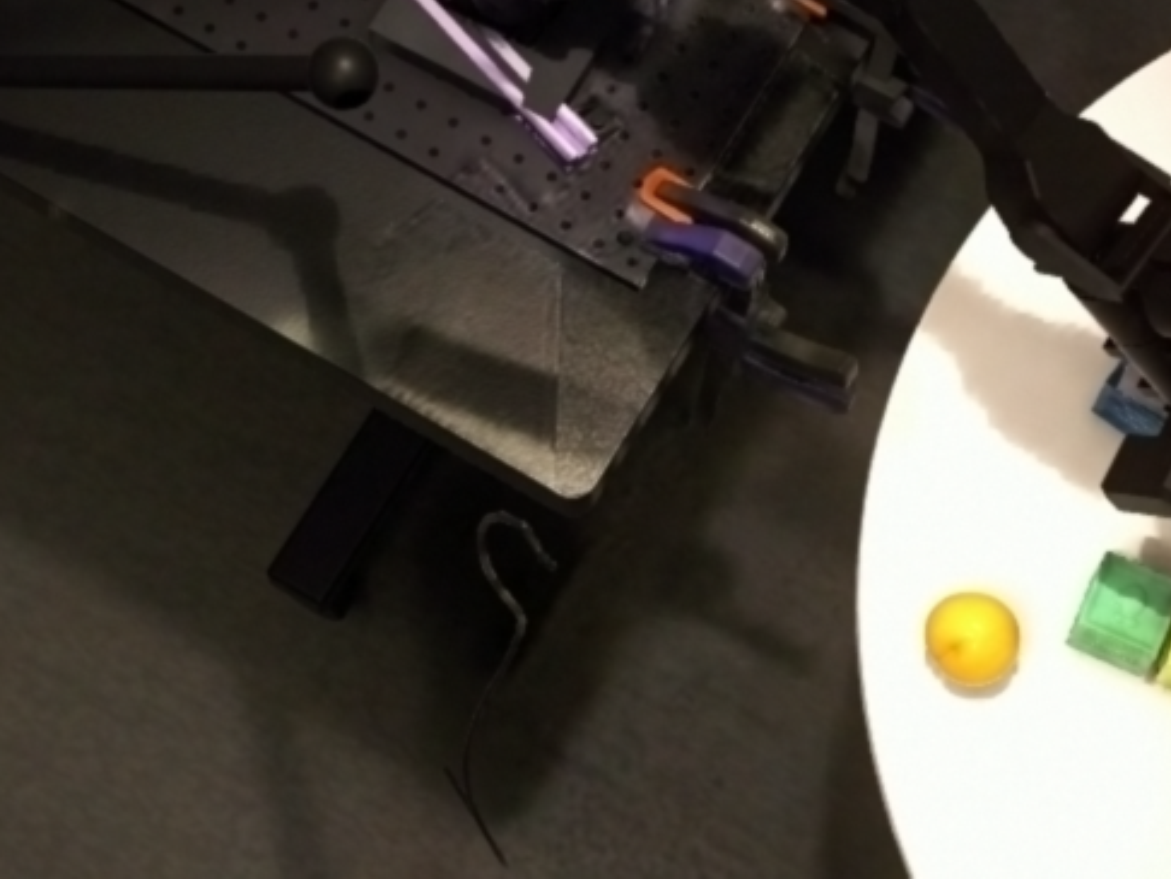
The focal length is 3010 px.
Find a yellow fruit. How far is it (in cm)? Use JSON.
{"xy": [967, 649], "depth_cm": 191.5}
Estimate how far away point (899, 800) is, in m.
1.933
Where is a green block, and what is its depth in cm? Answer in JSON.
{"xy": [1119, 612], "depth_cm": 192.2}
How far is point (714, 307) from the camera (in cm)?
199.8
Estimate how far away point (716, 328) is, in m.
2.032
